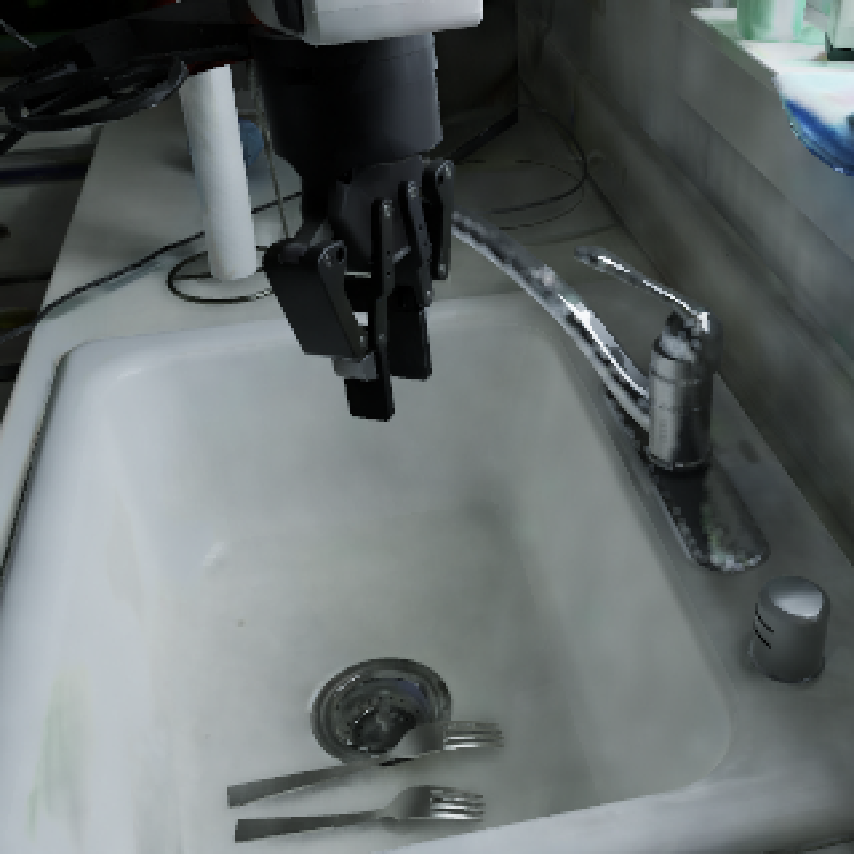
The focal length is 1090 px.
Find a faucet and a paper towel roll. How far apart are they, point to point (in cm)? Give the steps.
Faucet: pixel (676, 463), depth ≈ 79.1 cm
Paper towel roll: pixel (204, 94), depth ≈ 98.9 cm
Offset in the image plane ≈ 52.3 cm
Depth offset = 98.9 - 79.1 = 19.8 cm
Distance = √(offset in the image plane² + depth offset²) = √(52.3² + 19.8²) = 55.9 cm
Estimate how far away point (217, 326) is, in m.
1.001
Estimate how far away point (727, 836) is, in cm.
55.3
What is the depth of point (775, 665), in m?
0.632
